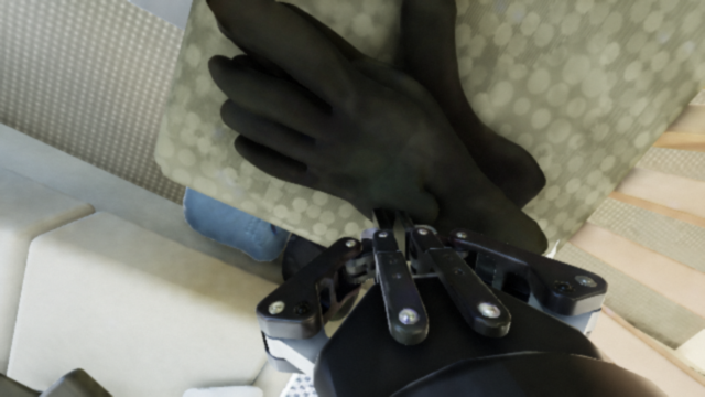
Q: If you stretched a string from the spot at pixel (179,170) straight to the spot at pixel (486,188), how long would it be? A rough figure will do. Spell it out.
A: ten inches
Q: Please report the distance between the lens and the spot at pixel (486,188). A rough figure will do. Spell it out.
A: six inches
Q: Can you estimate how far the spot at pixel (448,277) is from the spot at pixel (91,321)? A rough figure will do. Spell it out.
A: thirty-three inches
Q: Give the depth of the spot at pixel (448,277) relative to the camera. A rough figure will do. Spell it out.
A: three inches
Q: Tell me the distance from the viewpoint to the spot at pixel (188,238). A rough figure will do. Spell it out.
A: thirty inches
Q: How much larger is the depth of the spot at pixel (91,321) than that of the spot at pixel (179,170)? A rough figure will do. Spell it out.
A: fourteen inches
